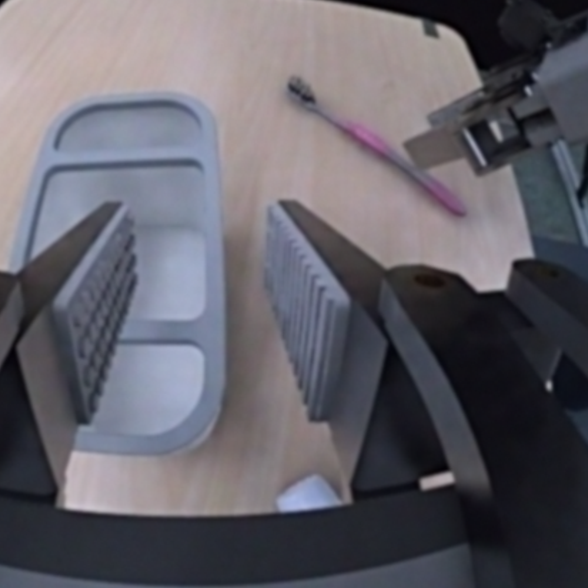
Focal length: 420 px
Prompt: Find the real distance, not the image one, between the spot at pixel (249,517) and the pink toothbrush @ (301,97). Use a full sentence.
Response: A string stretched from the spot at pixel (249,517) to the pink toothbrush @ (301,97) would measure 348 millimeters.

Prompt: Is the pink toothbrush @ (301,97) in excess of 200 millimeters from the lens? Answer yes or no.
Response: yes

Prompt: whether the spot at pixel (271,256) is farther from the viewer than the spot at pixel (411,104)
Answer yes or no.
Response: no

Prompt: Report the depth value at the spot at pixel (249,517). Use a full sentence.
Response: Seen from the camera, the spot at pixel (249,517) lies at a depth of 24 millimeters.

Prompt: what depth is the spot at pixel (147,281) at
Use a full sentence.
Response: Along the camera's viewing axis, the spot at pixel (147,281) is 250 millimeters out.

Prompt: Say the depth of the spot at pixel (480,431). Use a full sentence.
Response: The spot at pixel (480,431) is at a depth of 25 millimeters.

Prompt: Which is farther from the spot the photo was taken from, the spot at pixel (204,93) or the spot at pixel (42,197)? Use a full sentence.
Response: Between the spot at pixel (204,93) and the spot at pixel (42,197), the object deeper in the scene is the spot at pixel (204,93).

